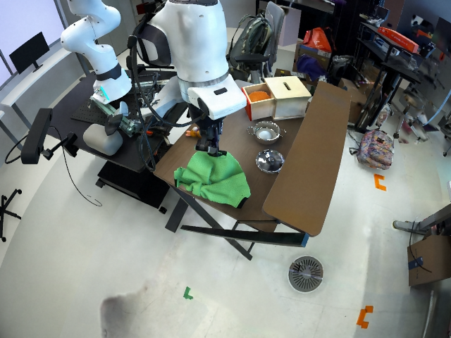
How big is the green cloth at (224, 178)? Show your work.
Real span ≈ 17.0 cm
Opposite edges: (187, 164), (249, 187)
Span in pixels = sqrt((249 - 187)^2 + (187 - 164)^2) = 66 px
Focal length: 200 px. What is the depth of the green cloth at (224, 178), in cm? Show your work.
Distance from the camera = focal length * real span / span in pixels = 200 * 17.0 / 66 = 51.5 cm
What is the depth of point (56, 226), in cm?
125.8
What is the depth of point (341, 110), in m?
0.61
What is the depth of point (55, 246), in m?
1.16
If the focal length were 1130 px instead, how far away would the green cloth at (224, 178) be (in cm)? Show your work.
Distance from the camera = focal length * real span / span in pixels = 1130 * 17.0 / 66 = 291.1 cm
